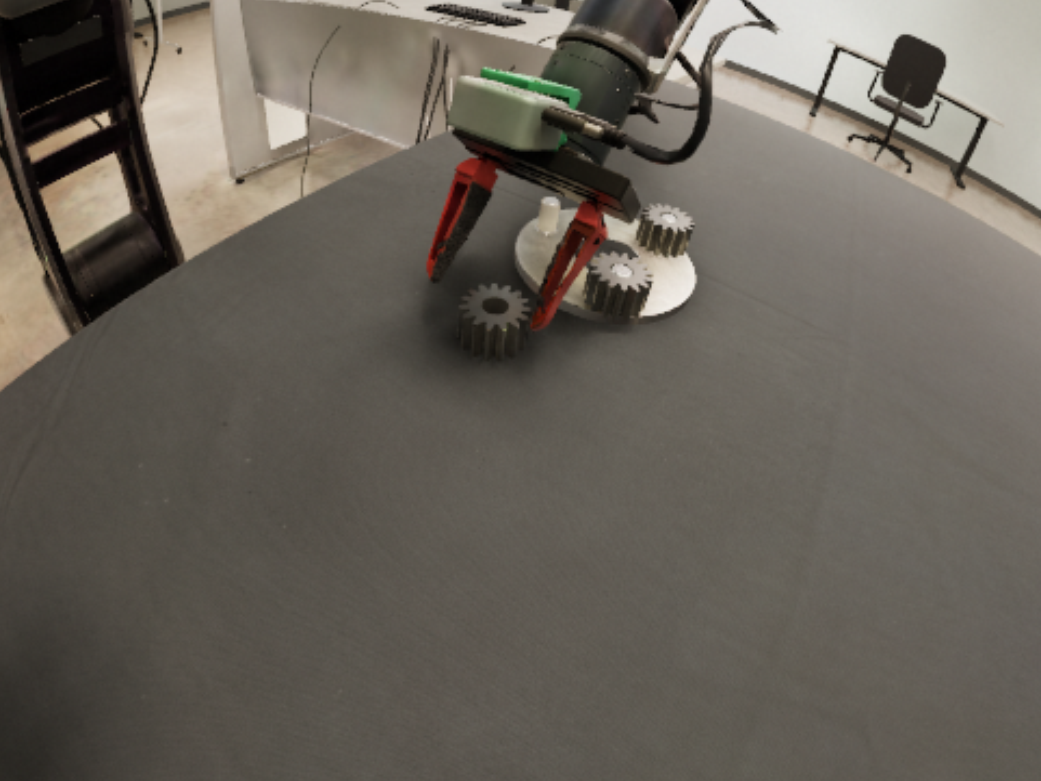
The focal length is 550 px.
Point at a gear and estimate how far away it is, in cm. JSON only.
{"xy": [598, 280], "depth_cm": 33.9}
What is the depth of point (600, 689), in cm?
18.6
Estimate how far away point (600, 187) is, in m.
0.270
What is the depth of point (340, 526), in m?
0.216
